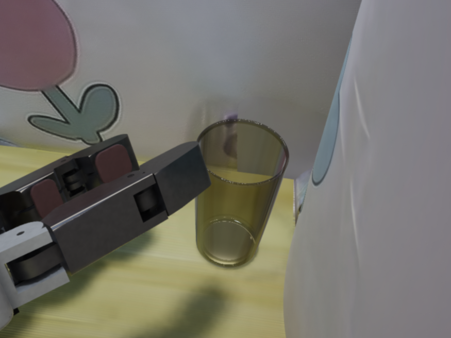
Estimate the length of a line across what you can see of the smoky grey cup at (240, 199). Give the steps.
Actual span ≈ 14.9 cm
Edge pixels: (239, 266), (243, 119)
Apparent span = √((243 − 239)² + (266 − 119)²) = 147 px
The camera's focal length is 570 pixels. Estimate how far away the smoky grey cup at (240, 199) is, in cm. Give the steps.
Depth = focal length × actual span ÷ apparent span = 570 × 14.9 ÷ 147 = 57.8 cm
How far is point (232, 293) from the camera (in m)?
0.55
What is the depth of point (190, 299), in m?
0.54
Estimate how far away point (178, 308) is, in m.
0.54
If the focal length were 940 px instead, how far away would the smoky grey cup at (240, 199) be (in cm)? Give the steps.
Depth = focal length × actual span ÷ apparent span = 940 × 14.9 ÷ 147 = 95.3 cm
